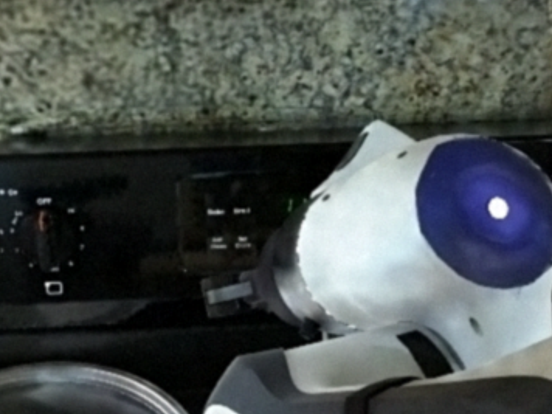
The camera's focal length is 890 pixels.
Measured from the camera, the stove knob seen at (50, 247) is 77.0 cm away.
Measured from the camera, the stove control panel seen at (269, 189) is 79.4 cm away.
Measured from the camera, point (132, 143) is 79.8 cm away.
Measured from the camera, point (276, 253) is 52.3 cm away.
